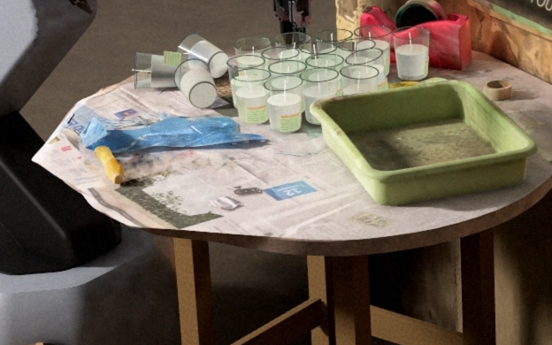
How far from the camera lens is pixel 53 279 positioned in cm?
480.4

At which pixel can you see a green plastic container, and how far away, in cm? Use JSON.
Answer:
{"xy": [387, 139], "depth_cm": 429.6}

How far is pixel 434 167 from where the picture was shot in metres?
4.012

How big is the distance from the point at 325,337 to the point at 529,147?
83.3 cm

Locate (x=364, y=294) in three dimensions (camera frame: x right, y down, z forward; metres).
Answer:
(0.147, 0.204, 4.168)

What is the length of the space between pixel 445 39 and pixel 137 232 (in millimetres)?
804

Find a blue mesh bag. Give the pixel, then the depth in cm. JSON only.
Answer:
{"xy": [164, 133], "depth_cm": 438.4}

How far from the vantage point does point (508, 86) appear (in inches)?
175.07

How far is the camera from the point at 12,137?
4932 millimetres

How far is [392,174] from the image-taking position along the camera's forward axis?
3.995 meters

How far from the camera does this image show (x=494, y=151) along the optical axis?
4.217 metres

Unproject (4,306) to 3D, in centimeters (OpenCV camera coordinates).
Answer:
(-51.9, 25.7, 476.8)

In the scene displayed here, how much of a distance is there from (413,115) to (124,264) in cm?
79.7

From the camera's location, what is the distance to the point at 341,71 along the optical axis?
14.374 ft

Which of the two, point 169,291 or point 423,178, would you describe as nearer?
point 423,178

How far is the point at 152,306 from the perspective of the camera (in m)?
4.893

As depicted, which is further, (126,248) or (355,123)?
(126,248)

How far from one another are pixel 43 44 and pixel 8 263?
0.463 metres

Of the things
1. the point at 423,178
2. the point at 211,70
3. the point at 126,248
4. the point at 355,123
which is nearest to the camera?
the point at 423,178

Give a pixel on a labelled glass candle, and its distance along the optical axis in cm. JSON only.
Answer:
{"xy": [412, 57], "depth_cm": 453.9}
